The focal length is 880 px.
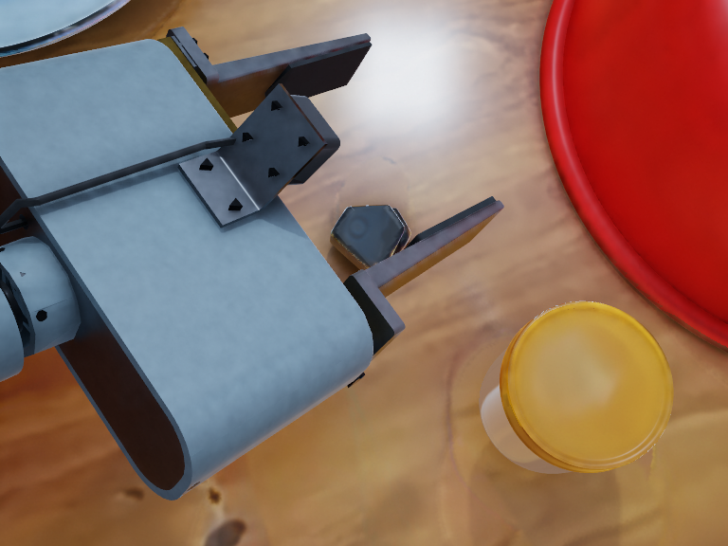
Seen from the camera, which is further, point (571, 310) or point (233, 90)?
point (571, 310)

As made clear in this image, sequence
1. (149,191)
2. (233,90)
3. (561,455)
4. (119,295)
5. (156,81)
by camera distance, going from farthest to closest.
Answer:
(561,455) → (233,90) → (156,81) → (149,191) → (119,295)

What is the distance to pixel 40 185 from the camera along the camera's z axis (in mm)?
275

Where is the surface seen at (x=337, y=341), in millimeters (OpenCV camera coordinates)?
(-9, 23, 299)

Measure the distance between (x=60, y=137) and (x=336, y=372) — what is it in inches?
4.73

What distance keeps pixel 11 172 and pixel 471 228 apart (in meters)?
0.182

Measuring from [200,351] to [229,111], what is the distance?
0.137 meters

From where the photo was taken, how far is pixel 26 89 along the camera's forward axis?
0.292 meters

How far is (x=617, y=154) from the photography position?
53.6cm

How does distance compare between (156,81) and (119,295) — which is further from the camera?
(156,81)

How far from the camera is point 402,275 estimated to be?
1.123 feet

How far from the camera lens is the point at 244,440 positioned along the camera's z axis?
27.5 centimetres

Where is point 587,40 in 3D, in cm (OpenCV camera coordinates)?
(14.4, -15.0, 56.5)

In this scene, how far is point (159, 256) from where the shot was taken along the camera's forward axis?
0.282 meters

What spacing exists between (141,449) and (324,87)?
0.648 feet

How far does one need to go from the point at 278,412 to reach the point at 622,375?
22.8 cm

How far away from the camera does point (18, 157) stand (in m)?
0.277

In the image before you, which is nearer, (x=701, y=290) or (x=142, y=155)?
(x=142, y=155)

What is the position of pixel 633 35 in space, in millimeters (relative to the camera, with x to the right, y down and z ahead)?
(157, -139, 511)

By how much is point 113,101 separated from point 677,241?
35.3 centimetres

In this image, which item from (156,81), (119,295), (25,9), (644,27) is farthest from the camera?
(25,9)

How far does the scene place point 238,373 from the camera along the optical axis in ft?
0.896

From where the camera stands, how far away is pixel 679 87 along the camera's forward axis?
479 mm
